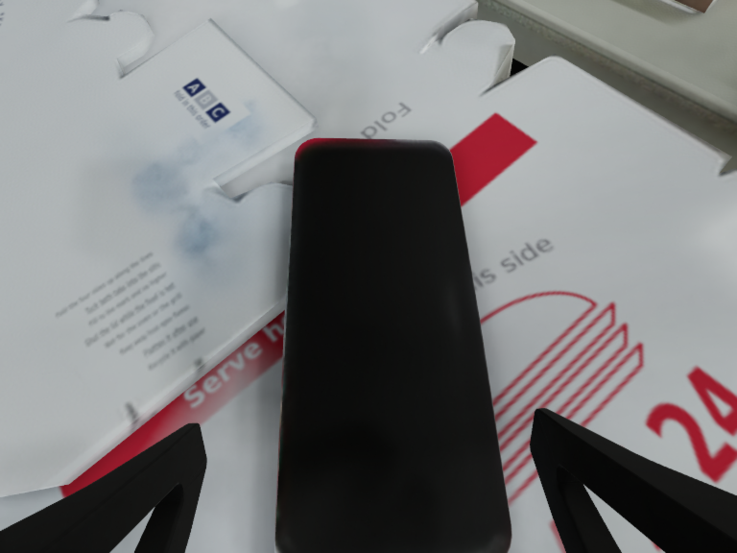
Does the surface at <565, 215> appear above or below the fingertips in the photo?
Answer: In the photo, the surface at <565, 215> is above the fingertips.
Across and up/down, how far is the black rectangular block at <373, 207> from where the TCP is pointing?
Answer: 5 mm to the right and 43 mm up, roughly.
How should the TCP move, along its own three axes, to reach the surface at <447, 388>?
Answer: In the end effector's frame, the offset from the fingertips to the surface at <447, 388> is 31 mm to the right, 14 mm down and 38 mm forward.
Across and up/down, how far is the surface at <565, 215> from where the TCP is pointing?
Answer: 90 mm to the right and 39 mm up, roughly.
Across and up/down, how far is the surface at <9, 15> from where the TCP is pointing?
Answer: 229 mm to the left and 142 mm up, roughly.
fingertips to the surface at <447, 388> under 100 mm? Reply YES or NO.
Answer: YES
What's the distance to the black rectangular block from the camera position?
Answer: Roughly 181 mm from the viewpoint.
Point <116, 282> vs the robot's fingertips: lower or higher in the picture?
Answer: Point <116, 282> is higher in the picture.
